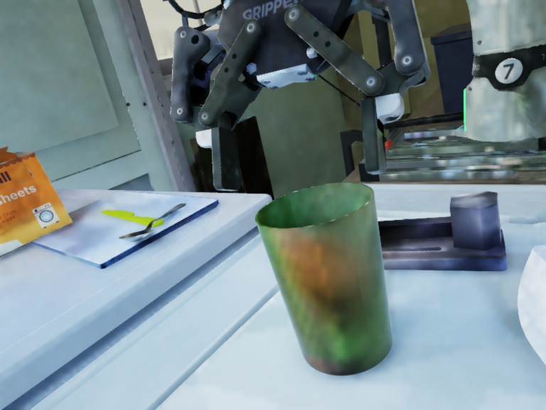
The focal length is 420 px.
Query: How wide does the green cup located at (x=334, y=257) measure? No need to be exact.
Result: 6 cm
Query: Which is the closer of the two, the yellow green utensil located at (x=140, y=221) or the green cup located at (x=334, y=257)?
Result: The green cup
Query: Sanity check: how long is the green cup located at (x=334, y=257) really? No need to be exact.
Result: 12 cm
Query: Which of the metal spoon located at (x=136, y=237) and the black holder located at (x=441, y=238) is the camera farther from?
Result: The metal spoon
